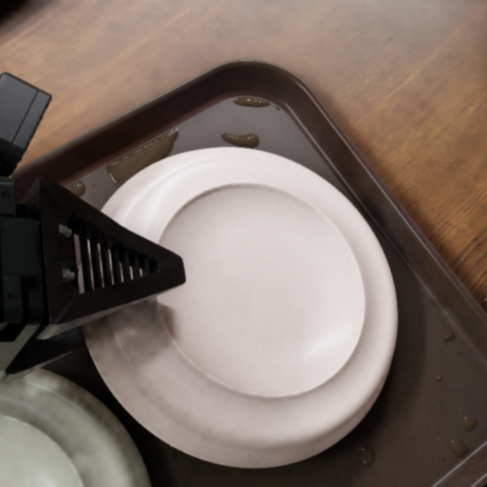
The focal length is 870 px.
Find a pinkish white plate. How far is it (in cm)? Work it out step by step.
Pixel: (313, 368)
Edges: (217, 464), (268, 153)
Apparent span = √((268 - 217)² + (464 - 153)²) = 315 px
Real span ≈ 17.5 cm
Depth = focal length · real span / apparent span = 870 · 17.5 / 315 = 48.3 cm
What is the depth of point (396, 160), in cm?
56.3
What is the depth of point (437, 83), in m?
0.591
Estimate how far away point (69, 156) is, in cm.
50.5
